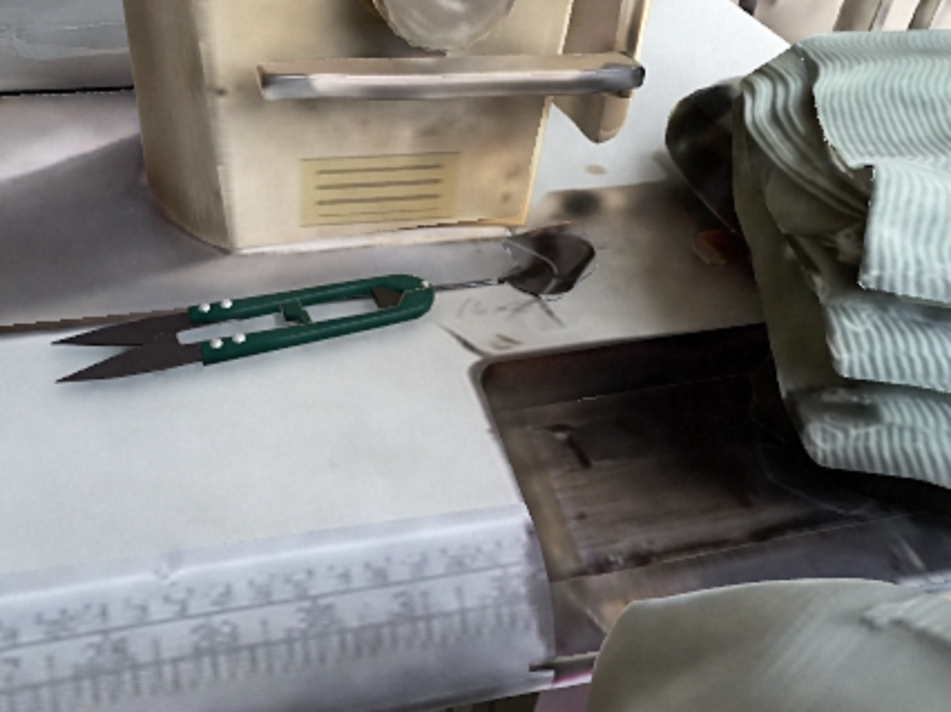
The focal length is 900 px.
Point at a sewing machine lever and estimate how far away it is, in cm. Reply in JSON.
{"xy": [411, 81], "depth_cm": 28.0}
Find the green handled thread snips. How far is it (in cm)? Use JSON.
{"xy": [411, 297], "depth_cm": 31.5}
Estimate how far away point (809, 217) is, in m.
0.275
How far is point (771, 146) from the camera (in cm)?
32.5
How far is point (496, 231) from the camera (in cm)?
35.9
